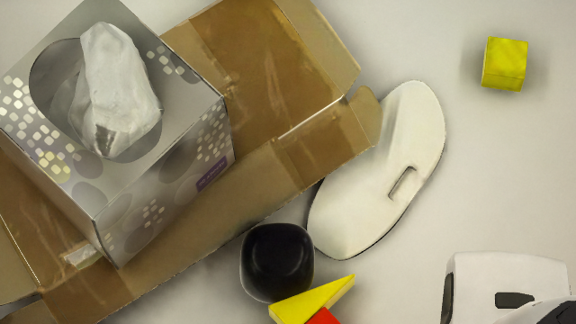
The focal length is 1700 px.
Query: Of the two, the yellow block located at (503, 50) and the tissue box located at (139, 119), which one is farther back?
Result: the yellow block
Query: When you look at this photo, can you tell me which of the two, the surface at (548, 300) or the surface at (3, 73), is positioned farther away from the camera that took it?
Result: the surface at (3, 73)
Query: Quick check: how far is the tissue box located at (139, 119) from the surface at (188, 236) in inches?
Result: 6 inches
